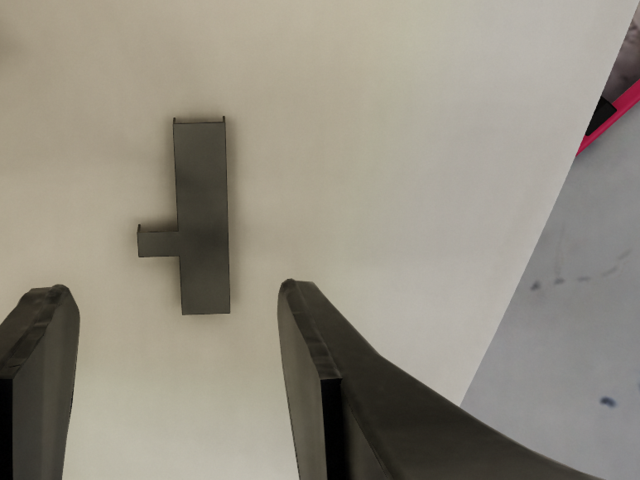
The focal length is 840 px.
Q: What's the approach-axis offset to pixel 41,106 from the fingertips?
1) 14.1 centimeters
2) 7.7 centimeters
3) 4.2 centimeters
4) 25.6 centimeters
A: 3) 4.2 centimeters
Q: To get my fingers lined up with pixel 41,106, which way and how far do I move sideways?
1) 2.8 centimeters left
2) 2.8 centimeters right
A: 1) 2.8 centimeters left
